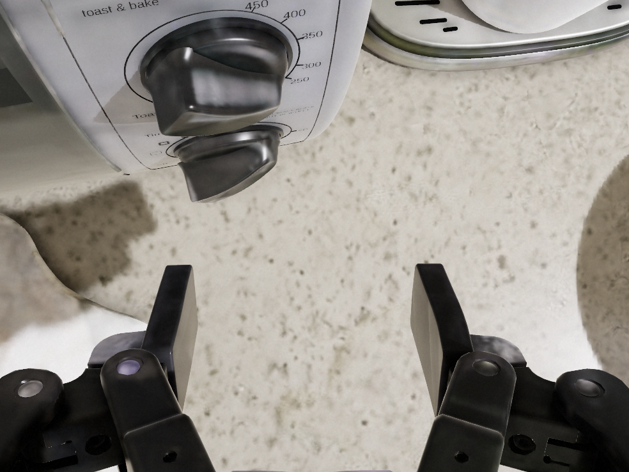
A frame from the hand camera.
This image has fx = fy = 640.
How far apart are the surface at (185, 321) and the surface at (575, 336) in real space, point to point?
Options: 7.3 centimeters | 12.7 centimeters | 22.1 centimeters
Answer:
22.1 centimeters
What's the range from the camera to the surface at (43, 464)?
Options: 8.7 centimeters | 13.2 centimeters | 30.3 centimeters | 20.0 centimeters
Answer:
13.2 centimeters
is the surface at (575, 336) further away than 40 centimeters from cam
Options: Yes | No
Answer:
No
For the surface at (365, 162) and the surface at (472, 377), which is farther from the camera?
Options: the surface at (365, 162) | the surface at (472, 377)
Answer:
the surface at (365, 162)
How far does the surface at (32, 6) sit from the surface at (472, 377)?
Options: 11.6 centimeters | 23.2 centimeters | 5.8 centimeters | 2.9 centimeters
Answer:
11.6 centimeters
